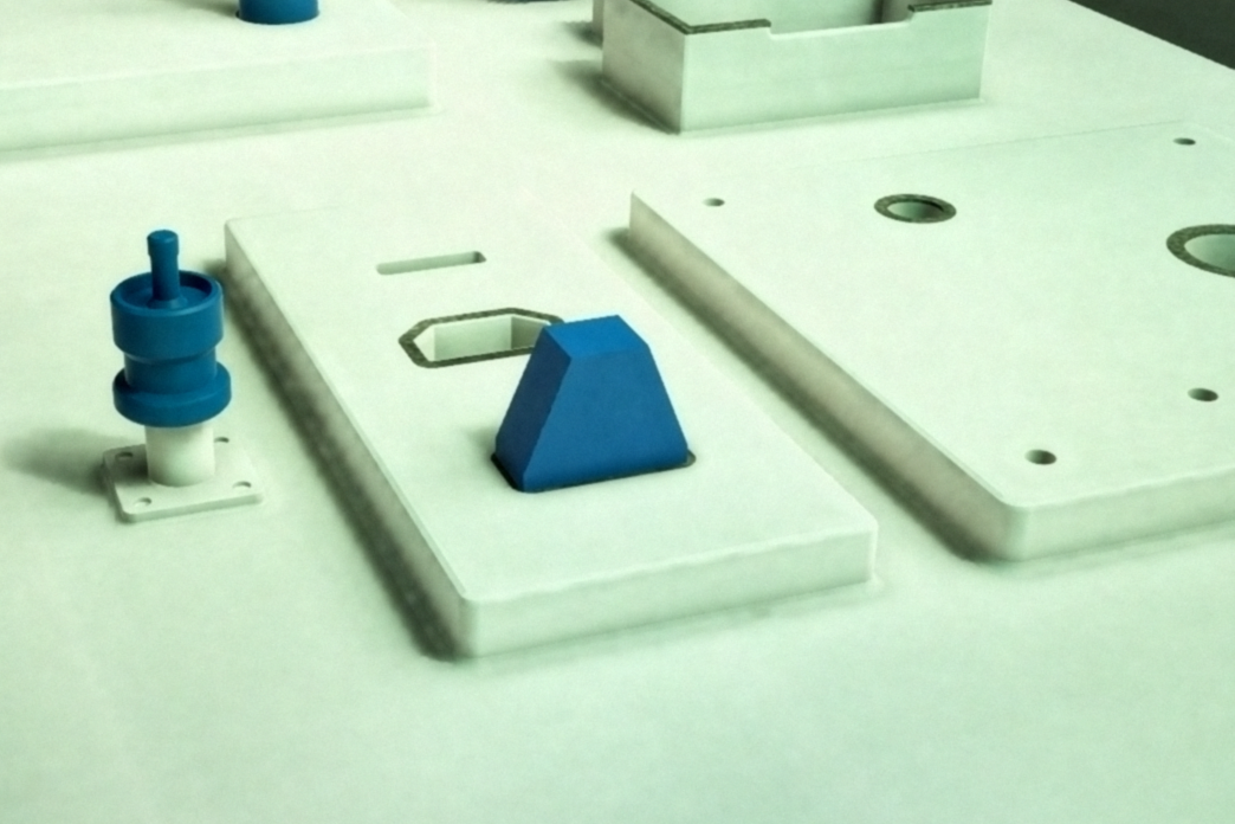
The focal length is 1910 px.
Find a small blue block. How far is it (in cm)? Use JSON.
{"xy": [584, 412], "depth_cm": 21.9}
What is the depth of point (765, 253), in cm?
28.5
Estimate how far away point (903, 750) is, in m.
0.192
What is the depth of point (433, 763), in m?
0.189
